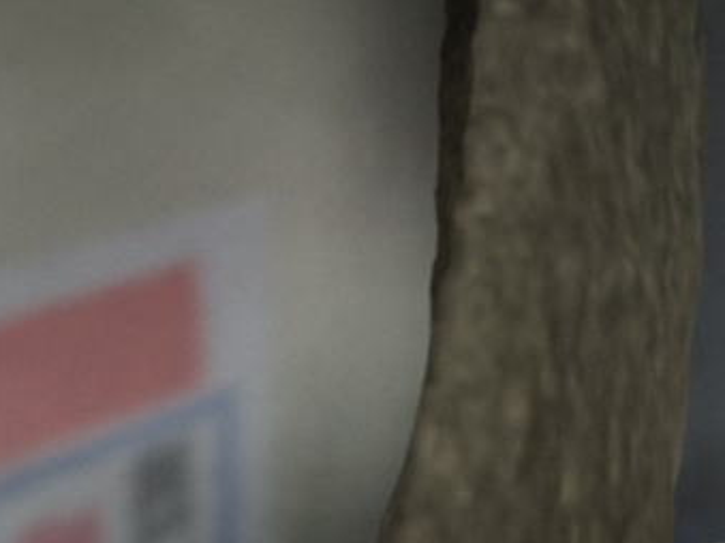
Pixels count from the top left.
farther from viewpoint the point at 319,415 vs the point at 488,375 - the point at 319,415
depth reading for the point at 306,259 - 162 millimeters
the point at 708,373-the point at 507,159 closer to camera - the point at 507,159
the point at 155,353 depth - 157 millimeters
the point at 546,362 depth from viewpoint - 112 millimeters
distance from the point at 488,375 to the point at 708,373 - 81 millimeters
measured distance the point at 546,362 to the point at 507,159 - 12 millimeters
